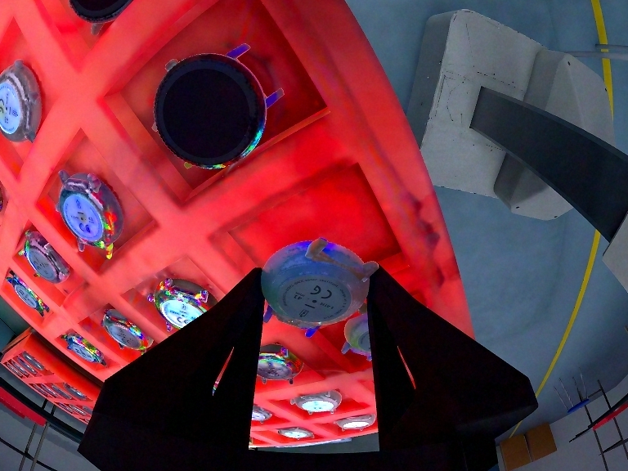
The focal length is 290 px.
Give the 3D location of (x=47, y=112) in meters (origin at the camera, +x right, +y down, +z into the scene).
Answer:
(-0.130, -0.060, 0.092)

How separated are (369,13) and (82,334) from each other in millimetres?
982

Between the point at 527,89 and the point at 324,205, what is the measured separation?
83.9 cm

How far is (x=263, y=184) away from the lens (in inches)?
4.14

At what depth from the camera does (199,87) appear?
8.4cm

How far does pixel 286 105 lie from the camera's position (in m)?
0.098

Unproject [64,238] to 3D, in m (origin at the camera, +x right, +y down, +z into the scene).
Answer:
(-0.141, 0.002, 0.123)

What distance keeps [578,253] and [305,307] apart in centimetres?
193.1

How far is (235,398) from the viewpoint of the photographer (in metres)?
0.088

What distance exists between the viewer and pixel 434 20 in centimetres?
60.8

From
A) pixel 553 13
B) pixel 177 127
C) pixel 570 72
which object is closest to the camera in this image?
pixel 177 127

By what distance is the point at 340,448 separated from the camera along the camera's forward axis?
24.64 inches

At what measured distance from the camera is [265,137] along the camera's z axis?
0.347 feet

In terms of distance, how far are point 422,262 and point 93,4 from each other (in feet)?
0.567

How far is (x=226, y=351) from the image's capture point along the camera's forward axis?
0.229 ft

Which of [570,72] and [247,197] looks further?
[570,72]

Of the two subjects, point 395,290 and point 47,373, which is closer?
point 395,290

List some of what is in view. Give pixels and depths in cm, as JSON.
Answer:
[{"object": "round watch", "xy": [321, 291], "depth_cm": 10.5}]
